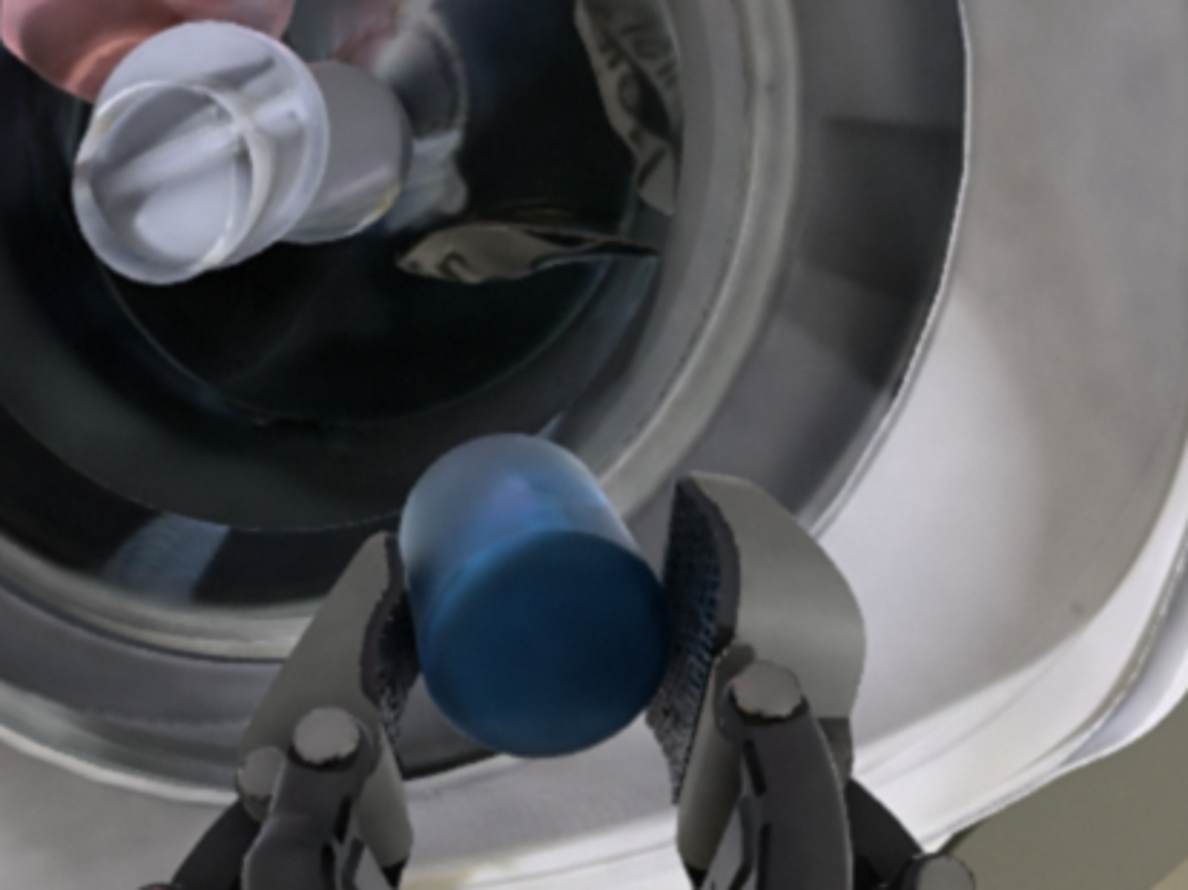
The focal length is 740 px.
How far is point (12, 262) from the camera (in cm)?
34.3
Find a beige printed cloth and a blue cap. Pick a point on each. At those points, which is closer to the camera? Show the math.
Beige printed cloth: pixel (632, 99), depth ≈ 30.8 cm
Blue cap: pixel (532, 607), depth ≈ 10.5 cm
Comparison: 10.5 < 30.8
Closer to the camera: blue cap
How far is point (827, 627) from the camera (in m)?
0.09
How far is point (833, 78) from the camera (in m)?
0.18
